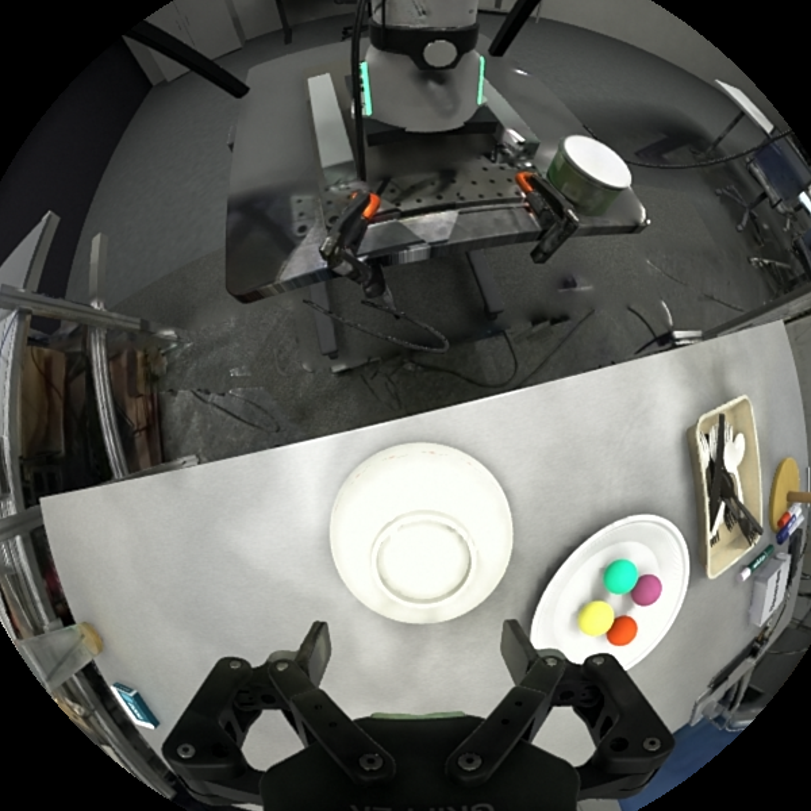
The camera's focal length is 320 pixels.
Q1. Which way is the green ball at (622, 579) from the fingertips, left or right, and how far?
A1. Right by 211 mm

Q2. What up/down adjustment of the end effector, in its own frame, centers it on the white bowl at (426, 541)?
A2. Up by 25 mm

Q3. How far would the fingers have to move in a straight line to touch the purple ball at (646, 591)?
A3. 288 mm

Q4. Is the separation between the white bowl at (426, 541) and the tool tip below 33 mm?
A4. No

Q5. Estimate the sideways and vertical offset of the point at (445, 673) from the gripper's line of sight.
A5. Right by 35 mm and down by 169 mm

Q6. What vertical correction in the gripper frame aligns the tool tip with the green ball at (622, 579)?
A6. Down by 50 mm

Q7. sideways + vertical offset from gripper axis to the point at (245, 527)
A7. Left by 176 mm and up by 3 mm

